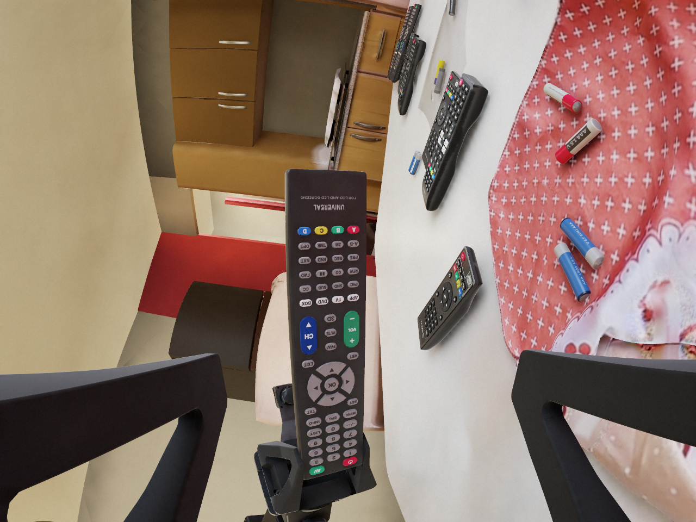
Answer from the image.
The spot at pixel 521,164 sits 26.3 cm from the camera.
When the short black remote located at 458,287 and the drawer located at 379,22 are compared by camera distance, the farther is the drawer.
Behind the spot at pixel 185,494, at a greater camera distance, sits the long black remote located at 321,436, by 16.3 cm.
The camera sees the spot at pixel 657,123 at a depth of 11.5 cm.
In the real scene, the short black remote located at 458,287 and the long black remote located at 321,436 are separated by 19.2 cm, point to point.
